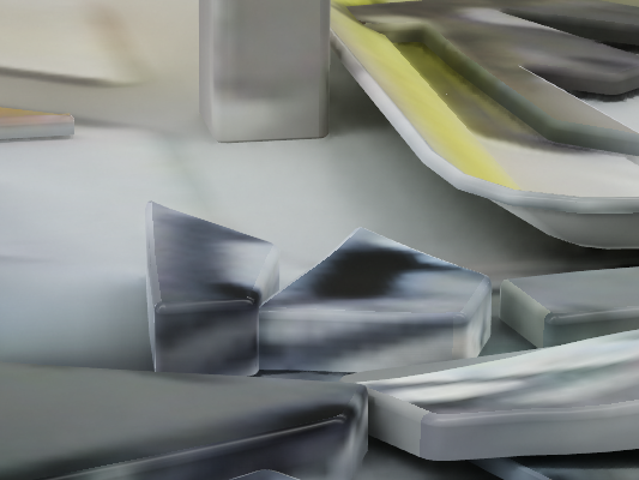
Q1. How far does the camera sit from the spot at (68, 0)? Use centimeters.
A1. 83.5

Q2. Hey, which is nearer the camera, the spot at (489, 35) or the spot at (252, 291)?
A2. spot at (252, 291)

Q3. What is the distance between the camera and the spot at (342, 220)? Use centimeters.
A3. 64.7

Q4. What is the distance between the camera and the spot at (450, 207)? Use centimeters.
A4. 65.7

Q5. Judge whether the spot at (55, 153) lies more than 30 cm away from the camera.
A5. Yes

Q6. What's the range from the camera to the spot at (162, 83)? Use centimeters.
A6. 75.3

